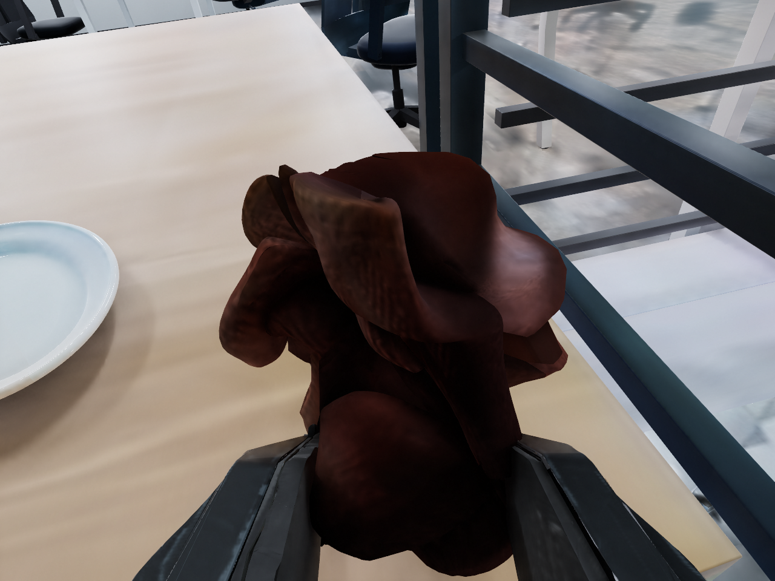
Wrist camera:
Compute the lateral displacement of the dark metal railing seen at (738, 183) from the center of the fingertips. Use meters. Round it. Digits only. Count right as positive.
0.17
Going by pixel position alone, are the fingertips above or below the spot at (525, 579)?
above
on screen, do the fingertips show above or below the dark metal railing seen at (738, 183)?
below
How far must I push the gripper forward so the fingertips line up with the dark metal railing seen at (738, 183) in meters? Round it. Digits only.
0.14
